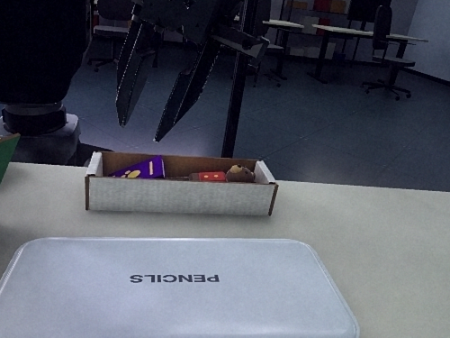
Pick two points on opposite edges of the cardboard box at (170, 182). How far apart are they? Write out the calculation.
Real span ≈ 17.8 cm
Edge pixels: (84, 180), (278, 186)
Span in pixels = √((278 − 84)² + (186 − 180)²) = 194 px
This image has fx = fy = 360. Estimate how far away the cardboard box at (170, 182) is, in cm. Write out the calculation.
Depth = focal length × real span ÷ span in pixels = 360 × 17.8 ÷ 194 = 33.0 cm
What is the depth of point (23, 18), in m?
0.44
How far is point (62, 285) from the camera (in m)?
0.20
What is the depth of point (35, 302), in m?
0.19
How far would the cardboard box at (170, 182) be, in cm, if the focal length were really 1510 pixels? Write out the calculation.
Depth = focal length × real span ÷ span in pixels = 1510 × 17.8 ÷ 194 = 138.5 cm
